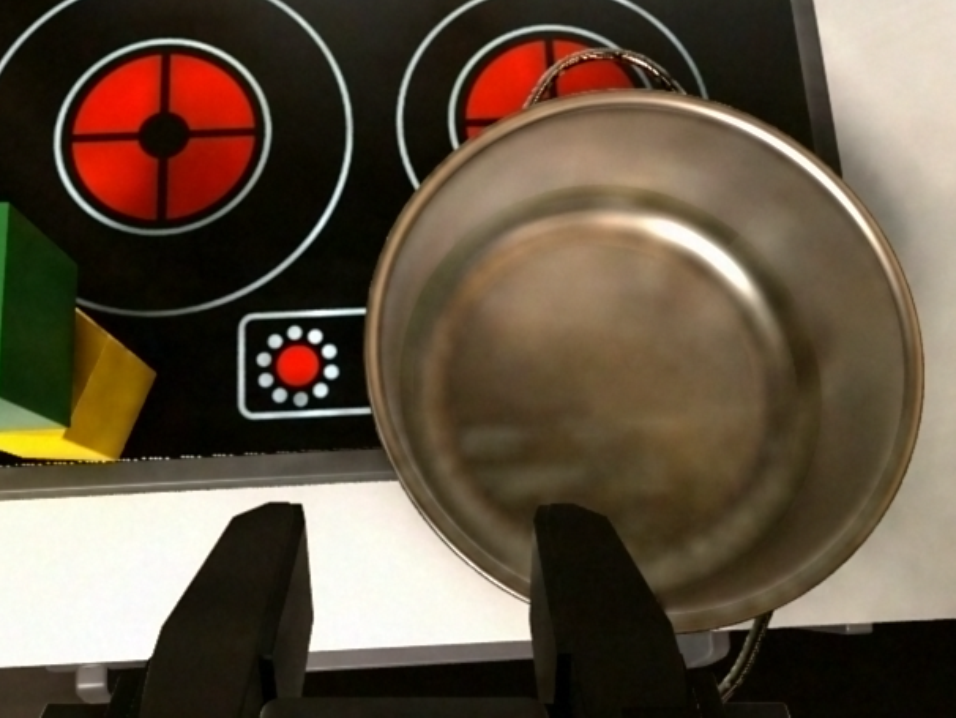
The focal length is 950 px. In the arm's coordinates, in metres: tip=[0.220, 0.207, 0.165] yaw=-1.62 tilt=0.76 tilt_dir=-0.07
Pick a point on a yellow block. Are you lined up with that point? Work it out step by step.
Yellow block: pixel (104, 425)
Going straight down, the gripper lands at: (426, 559)
Offset right in the image ~ -0.077 m
Offset up in the image ~ 0.031 m
Image right, in the arm's axes = (cos(yaw), sin(yaw)) = (cos(-1.62), sin(-1.62)) = (-0.049, -0.999)
Image up, in the arm's axes = (-sin(yaw), cos(yaw)) = (0.999, -0.049)
Move = offset right * image right + offset up * image up = -0.077 * (-0.049, -0.999) + 0.031 * (0.999, -0.049) = (0.035, 0.075) m
New position = tip + move = (0.220, 0.207) + (0.035, 0.075) = (0.255, 0.282) m
Distance to move = sqrt(0.035**2 + 0.075**2) = 0.083 m
Lined up (within 0.02 m)? 0.083 >= 0.02, so no
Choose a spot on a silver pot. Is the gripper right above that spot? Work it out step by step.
Silver pot: pixel (709, 251)
Going straight down, the gripper lands at: (426, 559)
Offset right in the image ~ 0.078 m
Offset up in the image ~ 0.082 m
Image right, in the arm's axes = (cos(yaw), sin(yaw)) = (cos(-1.62), sin(-1.62)) = (-0.049, -0.999)
Image up, in the arm's axes = (-sin(yaw), cos(yaw)) = (0.999, -0.049)
Move = offset right * image right + offset up * image up = 0.078 * (-0.049, -0.999) + 0.082 * (0.999, -0.049) = (0.078, -0.082) m
New position = tip + move = (0.220, 0.207) + (0.078, -0.082) = (0.298, 0.125) m
Distance to move = sqrt(0.078**2 + (-0.082)**2) = 0.113 m
Lined up (within 0.02 m)? 0.113 >= 0.02, so no
